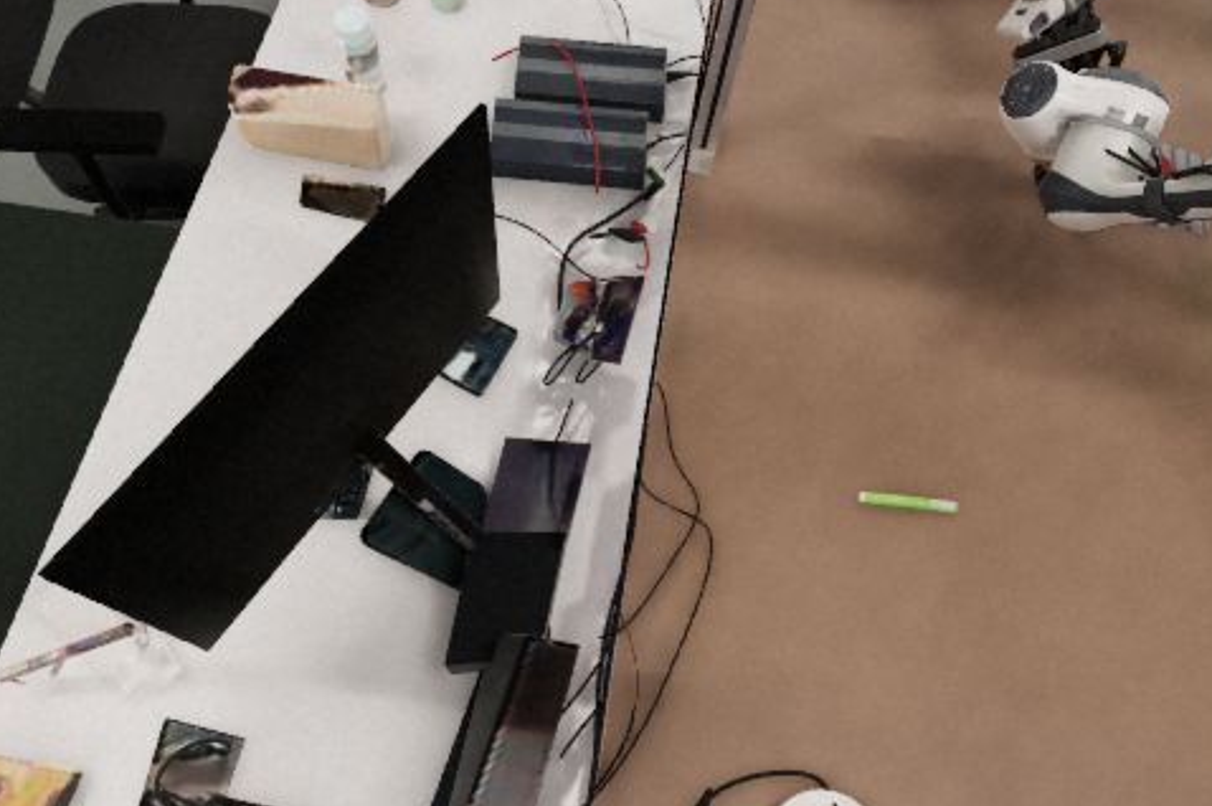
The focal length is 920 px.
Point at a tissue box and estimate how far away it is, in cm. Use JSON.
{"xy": [356, 120], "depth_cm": 135.0}
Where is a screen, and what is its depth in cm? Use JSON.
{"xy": [244, 452], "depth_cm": 80.4}
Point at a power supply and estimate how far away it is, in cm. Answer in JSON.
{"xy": [543, 148], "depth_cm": 140.9}
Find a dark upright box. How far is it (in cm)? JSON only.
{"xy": [480, 784], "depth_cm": 93.4}
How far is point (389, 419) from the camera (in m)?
1.035
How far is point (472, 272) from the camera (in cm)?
103.1
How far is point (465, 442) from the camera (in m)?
1.252
